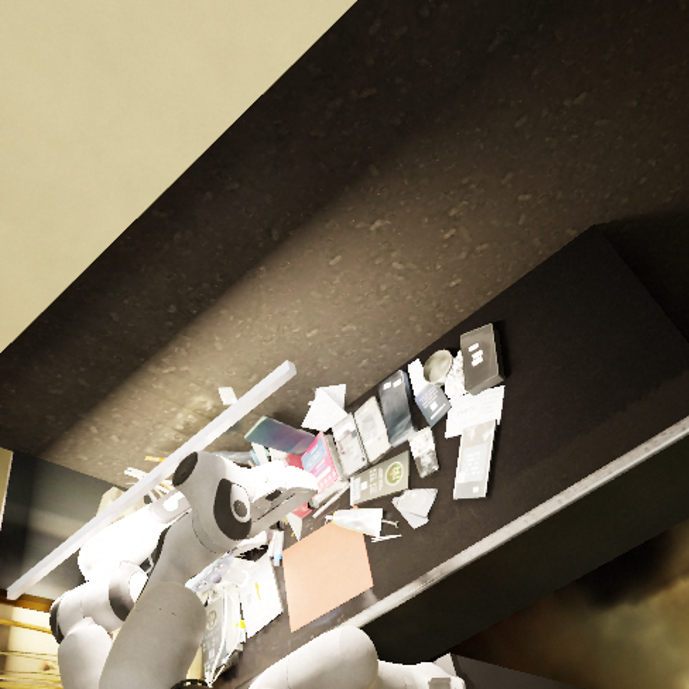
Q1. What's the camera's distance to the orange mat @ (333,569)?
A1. 5.6 ft

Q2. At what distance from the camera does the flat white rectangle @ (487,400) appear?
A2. 5.3 ft

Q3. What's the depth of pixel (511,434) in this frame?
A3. 5.0 ft

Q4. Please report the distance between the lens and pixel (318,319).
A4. 5.5 ft

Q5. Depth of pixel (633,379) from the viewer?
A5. 4.6 ft

